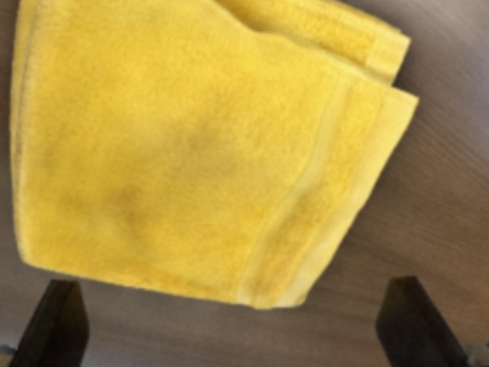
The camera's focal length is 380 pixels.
Q: Relative to the gripper, how far over to the left or right is the yellow towel near (x=196, y=158)?
A: 0.5 inches to the left.
Q: Relative to the gripper, how far over to the left or right is the spot at pixel (x=376, y=7)?
a) 2.8 inches to the left
b) 2.8 inches to the right
A: b) 2.8 inches to the right
Q: Relative to the gripper, how far over to the left or right is the spot at pixel (x=42, y=70)?
a) 2.7 inches to the left
b) 2.7 inches to the right
A: a) 2.7 inches to the left
Q: After a 2.2 inches push forward along its pointing axis, is the end effector still shy of the yellow towel near (x=196, y=158)?
a) No
b) Yes
A: b) Yes
Q: From what the wrist cam shows, up or down to be dead-on the yellow towel near (x=196, y=158)?
a) down
b) up
A: b) up
